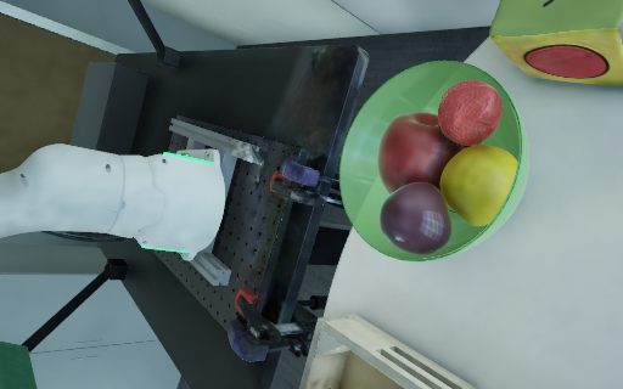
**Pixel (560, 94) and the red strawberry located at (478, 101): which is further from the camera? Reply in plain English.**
Pixel (560, 94), I'd say.

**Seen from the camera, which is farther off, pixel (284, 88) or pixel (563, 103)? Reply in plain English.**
I'd go with pixel (284, 88).

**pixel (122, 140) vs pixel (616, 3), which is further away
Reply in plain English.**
Looks like pixel (122, 140).

